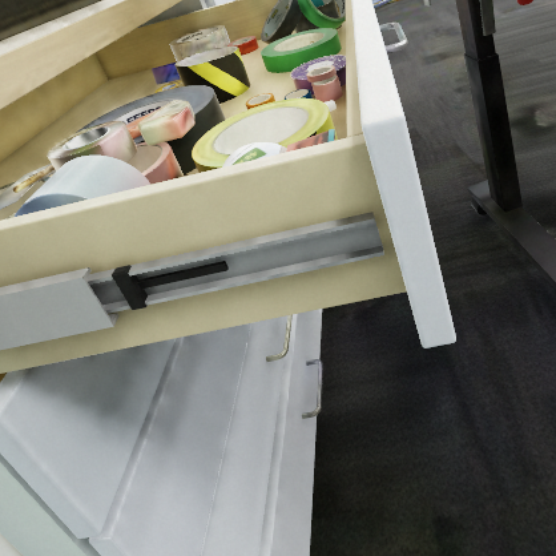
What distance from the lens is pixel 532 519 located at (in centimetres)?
85.7

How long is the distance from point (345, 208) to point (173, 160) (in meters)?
0.198

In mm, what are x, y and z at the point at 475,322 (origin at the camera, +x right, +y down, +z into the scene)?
(459, 80, 1135)

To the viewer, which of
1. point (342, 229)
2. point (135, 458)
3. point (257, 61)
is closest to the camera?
point (342, 229)

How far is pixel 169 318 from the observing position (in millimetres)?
328

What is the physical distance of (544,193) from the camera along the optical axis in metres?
1.335

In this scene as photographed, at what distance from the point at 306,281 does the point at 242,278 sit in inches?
1.44

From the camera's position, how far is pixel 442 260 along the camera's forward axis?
130.8cm

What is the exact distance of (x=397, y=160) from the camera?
204 millimetres

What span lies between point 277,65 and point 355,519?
2.514 ft

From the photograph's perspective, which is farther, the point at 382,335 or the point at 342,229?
the point at 382,335

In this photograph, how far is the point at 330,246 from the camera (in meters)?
0.276

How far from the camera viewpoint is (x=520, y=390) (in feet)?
3.257

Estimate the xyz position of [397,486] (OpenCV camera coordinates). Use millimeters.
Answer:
(223, 328, 979)

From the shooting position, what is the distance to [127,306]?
0.315 m

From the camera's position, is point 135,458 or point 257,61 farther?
point 257,61

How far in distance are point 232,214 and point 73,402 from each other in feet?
0.773
